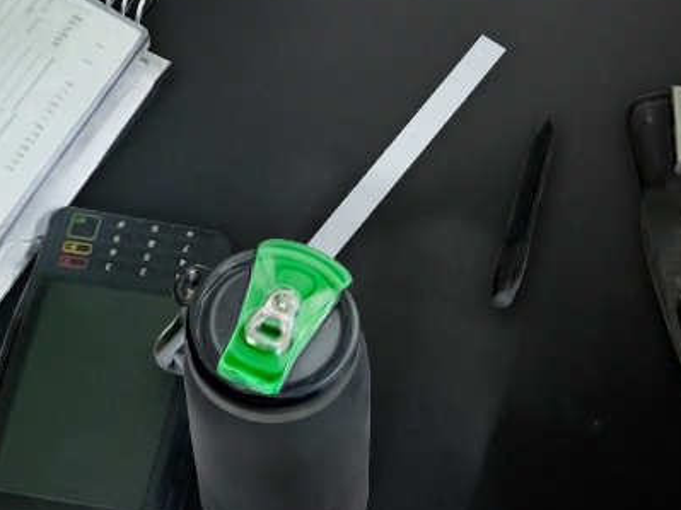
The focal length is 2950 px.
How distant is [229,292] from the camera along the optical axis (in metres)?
1.09

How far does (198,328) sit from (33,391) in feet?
0.51

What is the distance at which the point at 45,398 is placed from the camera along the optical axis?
1.22 meters

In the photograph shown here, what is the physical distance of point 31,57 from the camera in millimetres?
1324

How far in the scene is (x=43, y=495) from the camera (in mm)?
1185

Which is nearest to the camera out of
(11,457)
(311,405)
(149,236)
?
(311,405)

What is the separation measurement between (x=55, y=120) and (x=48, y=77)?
2.2 cm

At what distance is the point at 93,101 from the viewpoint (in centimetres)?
131.5

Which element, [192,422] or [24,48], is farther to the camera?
[24,48]

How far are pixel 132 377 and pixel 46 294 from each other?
0.06 meters

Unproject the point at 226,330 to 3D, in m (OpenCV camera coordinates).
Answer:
(-0.042, 0.028, 1.083)

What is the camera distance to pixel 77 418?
3.966 ft

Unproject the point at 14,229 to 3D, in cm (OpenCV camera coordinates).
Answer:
(-14.4, -1.1, 130.3)

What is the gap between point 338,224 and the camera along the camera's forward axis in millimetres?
1311

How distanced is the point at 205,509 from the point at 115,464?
0.05m

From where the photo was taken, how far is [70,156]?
4.340ft
